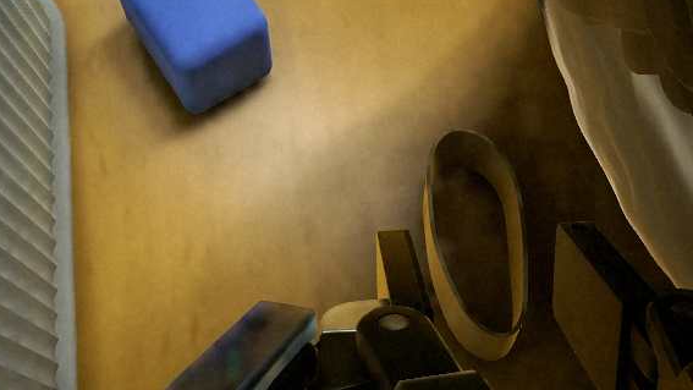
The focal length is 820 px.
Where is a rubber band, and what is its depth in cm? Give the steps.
Position in the image: (471, 149)
Edge pixels: (465, 128), (488, 360)
Size in pixels = √((488 − 465)² + (360 − 128)²) = 233 px
True size ≈ 5.9 cm
Depth = focal length × true size ÷ size in pixels = 820 × 5.9 ÷ 233 = 20.8 cm
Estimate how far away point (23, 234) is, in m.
0.191
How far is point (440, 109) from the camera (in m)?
0.228
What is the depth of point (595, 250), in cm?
15.3
